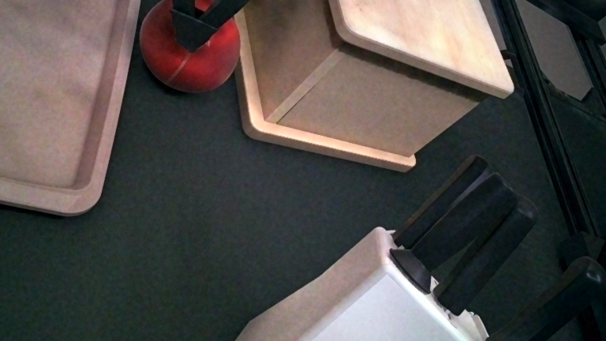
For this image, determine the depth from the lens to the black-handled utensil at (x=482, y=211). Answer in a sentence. I'd say 0.268 meters.
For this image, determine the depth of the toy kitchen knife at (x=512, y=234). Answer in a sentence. I'd say 0.276 meters.
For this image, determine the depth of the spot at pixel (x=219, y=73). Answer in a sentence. I'd say 0.415 meters.
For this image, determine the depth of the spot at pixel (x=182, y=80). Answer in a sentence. I'd say 0.411 meters.
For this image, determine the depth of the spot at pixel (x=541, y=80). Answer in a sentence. I'd say 0.743 meters.
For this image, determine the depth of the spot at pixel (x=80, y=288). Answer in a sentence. I'd say 0.335 meters.
